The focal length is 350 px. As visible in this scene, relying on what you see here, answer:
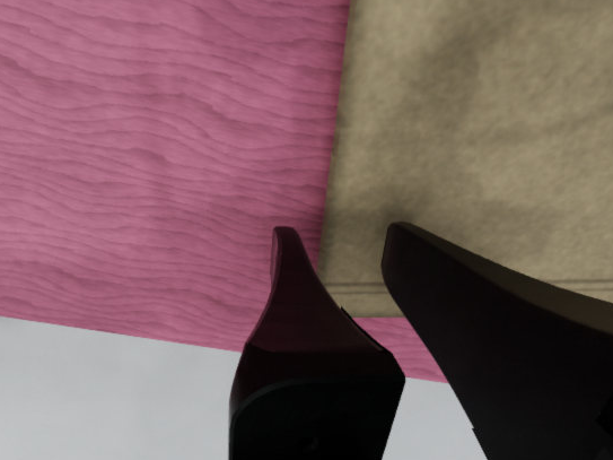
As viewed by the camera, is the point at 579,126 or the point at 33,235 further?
the point at 579,126

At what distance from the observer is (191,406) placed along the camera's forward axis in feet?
0.975

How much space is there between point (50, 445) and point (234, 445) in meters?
0.367

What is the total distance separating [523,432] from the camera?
0.092 metres

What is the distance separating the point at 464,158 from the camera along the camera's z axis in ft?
0.449

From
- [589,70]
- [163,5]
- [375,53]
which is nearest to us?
[163,5]

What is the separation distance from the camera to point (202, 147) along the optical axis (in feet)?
0.372

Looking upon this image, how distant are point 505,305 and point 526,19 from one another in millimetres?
84

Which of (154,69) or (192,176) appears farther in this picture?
(192,176)

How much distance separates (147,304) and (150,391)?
0.179 metres

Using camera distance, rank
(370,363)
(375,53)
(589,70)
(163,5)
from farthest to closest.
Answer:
(589,70)
(375,53)
(163,5)
(370,363)

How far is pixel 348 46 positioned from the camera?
4.19 inches

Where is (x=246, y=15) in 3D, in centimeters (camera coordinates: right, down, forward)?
(-2.0, -6.5, 9.6)

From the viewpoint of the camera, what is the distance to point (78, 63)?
0.287ft

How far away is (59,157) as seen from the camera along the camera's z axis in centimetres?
10.0

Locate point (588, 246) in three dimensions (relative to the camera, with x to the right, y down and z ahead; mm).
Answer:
(97, 3, 172)

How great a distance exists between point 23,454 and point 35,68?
0.377 meters

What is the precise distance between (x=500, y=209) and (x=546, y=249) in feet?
0.096

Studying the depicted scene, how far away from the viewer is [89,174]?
10.7 centimetres

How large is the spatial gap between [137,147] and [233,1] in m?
0.056

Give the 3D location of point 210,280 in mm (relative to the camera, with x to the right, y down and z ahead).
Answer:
(-45, 20, 144)

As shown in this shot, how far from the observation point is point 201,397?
29.4 centimetres

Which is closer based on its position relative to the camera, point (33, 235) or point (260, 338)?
point (260, 338)
